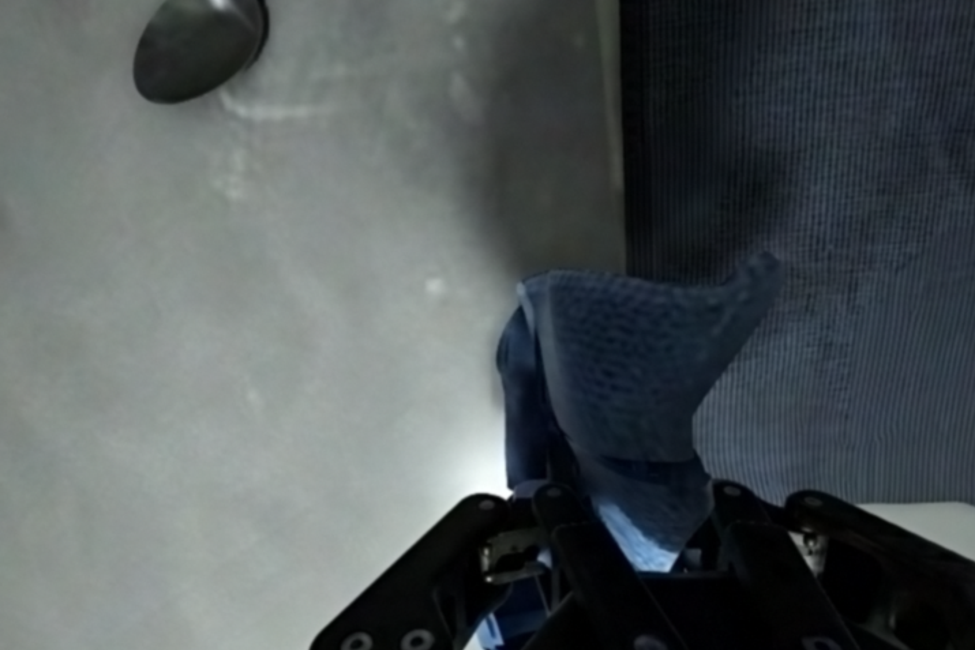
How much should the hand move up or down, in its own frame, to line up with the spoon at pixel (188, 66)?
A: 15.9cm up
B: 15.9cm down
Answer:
A
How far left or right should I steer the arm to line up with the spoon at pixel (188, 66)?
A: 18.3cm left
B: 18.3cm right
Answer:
A
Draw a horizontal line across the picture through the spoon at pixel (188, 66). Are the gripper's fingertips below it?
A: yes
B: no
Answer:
A
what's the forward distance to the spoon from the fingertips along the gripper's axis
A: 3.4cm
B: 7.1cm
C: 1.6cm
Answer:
B
